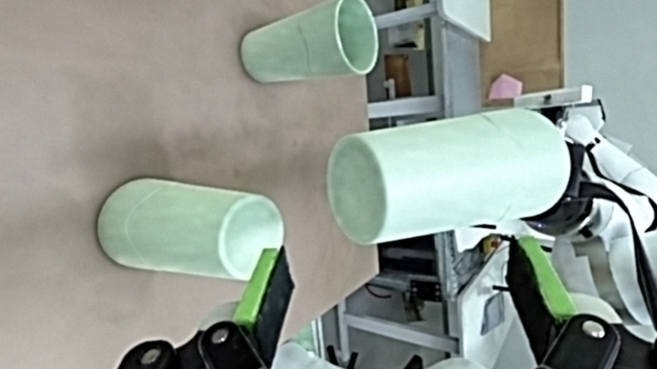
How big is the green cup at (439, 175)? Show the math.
Real span ≈ 17.3 cm
Opposite edges: (328, 194), (568, 154)
Span in the image = √((568 − 328)² + (194 − 154)²) = 243 px
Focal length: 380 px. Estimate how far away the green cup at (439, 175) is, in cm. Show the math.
Depth = focal length × real span / span in the image = 380 × 17.3 / 243 = 27.1 cm
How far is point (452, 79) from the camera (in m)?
1.450
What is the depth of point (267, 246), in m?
0.313
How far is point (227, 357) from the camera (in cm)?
10.3
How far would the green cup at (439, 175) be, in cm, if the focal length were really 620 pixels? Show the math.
Depth = focal length × real span / span in the image = 620 × 17.3 / 243 = 44.1 cm
